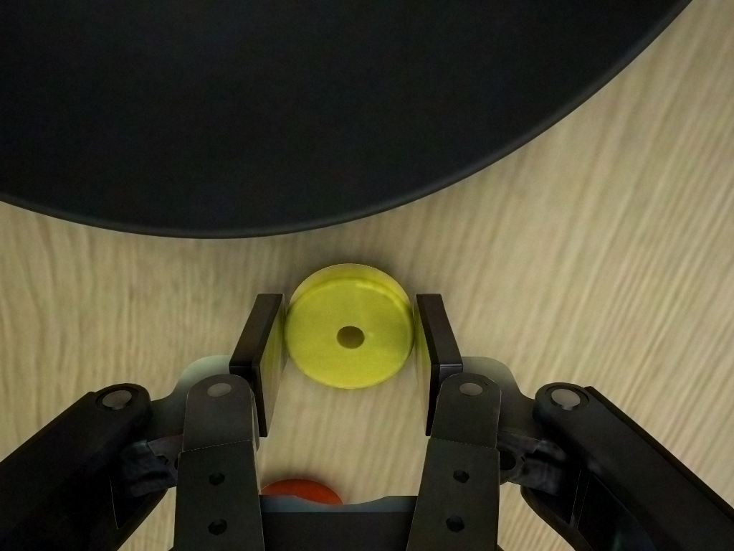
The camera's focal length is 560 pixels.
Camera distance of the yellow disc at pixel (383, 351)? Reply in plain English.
In camera coordinates, the yellow disc at pixel (383, 351) has a depth of 15.4 cm.
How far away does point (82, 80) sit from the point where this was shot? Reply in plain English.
The distance from the camera to point (82, 80) comes out to 11.5 cm.
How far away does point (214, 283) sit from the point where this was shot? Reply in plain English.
The range from the camera to point (214, 283) is 16.9 cm.
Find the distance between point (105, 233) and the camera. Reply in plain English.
Point (105, 233) is at a depth of 16.1 cm.
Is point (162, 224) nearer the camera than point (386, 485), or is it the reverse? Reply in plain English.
Looking at point (162, 224) and point (386, 485), what sits nearer the lens is point (162, 224).
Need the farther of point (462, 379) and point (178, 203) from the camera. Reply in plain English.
For point (462, 379) versus point (178, 203), the deeper object is point (462, 379).
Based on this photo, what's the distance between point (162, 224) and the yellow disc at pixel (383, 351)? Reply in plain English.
distance from point (162, 224) to the yellow disc at pixel (383, 351) is roughly 8.0 cm
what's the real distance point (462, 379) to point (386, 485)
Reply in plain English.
From point (462, 379) to point (386, 485) it is 10.6 cm.
